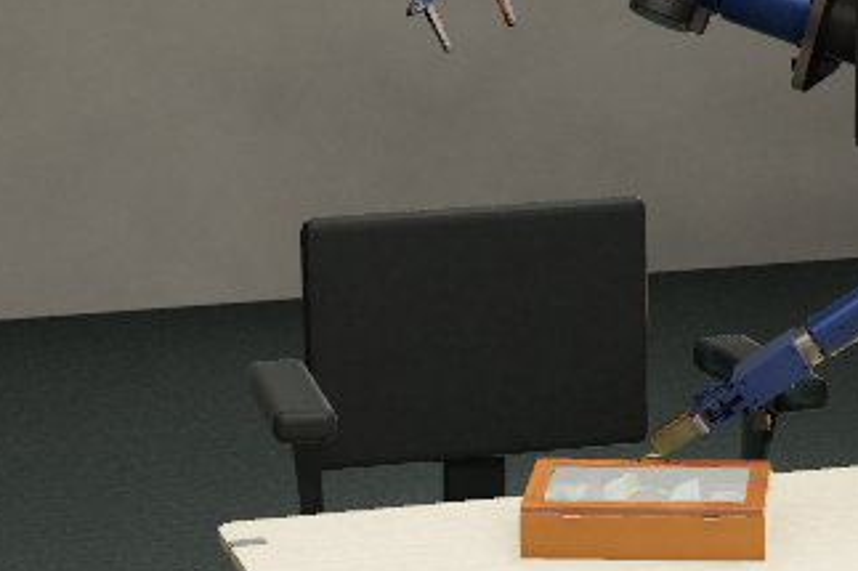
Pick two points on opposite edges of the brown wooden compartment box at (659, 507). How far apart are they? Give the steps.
Actual size ≈ 26.7 cm
Edge pixels: (520, 506), (772, 509)
Size in the image = √((772 - 520)² + (509 - 506)²) = 252 px
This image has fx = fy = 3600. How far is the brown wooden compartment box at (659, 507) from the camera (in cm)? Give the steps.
Distance = focal length × actual size / size in the image = 3600 × 26.7 / 252 = 381.4 cm
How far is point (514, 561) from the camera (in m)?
3.83
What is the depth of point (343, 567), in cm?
381.5
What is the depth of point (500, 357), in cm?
446.3
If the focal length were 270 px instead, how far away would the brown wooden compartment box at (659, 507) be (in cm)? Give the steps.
Distance = focal length × actual size / size in the image = 270 × 26.7 / 252 = 28.6 cm
